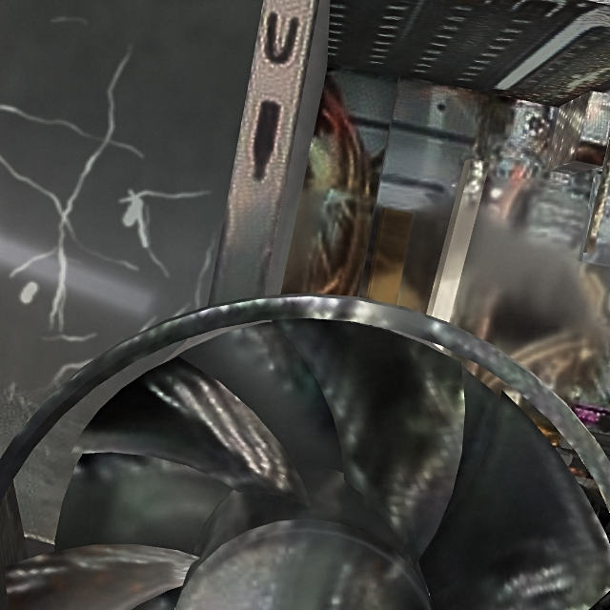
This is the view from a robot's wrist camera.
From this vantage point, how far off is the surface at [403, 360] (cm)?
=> around 10.6 centimetres
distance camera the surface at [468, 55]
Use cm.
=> around 29.5 centimetres
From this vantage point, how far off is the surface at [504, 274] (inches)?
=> around 14.0 inches
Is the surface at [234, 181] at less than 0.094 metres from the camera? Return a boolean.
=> false
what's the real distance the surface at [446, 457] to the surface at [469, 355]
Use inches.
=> around 0.7 inches
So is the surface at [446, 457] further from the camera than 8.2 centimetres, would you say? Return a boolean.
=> true
